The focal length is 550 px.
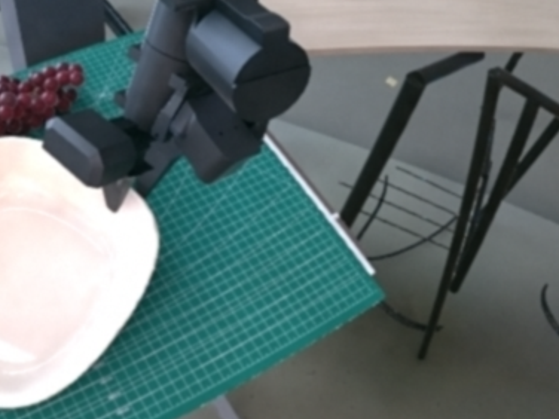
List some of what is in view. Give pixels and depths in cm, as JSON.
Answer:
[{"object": "red grapes", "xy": [5, 115], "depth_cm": 49.3}]

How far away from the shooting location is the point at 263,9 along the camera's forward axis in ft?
1.025

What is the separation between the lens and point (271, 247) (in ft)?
1.733

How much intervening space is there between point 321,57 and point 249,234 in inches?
57.44

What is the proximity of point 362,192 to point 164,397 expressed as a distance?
0.704 meters

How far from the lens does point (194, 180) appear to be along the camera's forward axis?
0.554 metres

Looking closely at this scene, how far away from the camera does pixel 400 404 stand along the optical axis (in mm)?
1224

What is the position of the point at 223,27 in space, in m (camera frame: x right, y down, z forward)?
(-0.031, -0.110, 0.317)

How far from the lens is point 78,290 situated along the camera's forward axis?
0.455 meters

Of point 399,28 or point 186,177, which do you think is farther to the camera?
point 399,28

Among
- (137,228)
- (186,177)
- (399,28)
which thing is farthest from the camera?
(399,28)

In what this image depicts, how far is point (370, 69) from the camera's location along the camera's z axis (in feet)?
6.193

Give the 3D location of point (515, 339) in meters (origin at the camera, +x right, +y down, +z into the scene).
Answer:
(0.660, 0.343, 1.393)

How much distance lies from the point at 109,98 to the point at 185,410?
14.21 inches

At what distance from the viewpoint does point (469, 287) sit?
4.768 feet

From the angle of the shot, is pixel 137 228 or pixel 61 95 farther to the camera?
pixel 61 95

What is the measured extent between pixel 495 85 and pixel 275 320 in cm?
43.8

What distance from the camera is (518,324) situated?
1.422m
